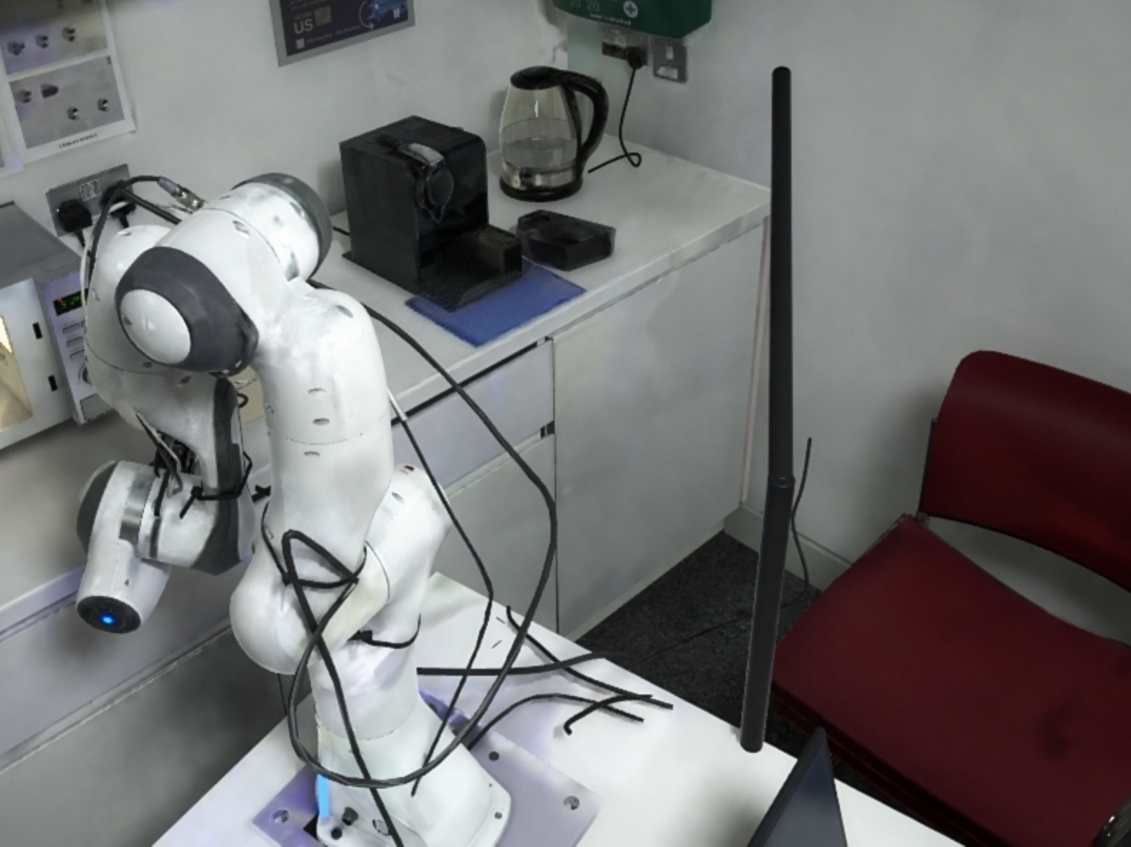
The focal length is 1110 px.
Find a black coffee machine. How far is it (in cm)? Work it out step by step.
Location: (444, 201)
Edges: (384, 125), (456, 307)
Size in the image = √((456 − 384)² + (307 − 125)²) = 196 px
Real size ≈ 34.8 cm
Depth = focal length × real size / size in the image = 1110 × 34.8 / 196 = 197.1 cm
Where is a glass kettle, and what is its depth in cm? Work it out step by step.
Location: (552, 134)
Edges: (536, 202), (564, 69)
Size in the image = √((564 − 536)² + (202 − 69)²) = 136 px
Real size ≈ 26.2 cm
Depth = focal length × real size / size in the image = 1110 × 26.2 / 136 = 213.8 cm
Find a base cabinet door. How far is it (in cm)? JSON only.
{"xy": [653, 435], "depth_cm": 218.6}
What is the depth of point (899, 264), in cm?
202.1
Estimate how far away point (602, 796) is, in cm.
122.7
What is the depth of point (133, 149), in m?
1.875
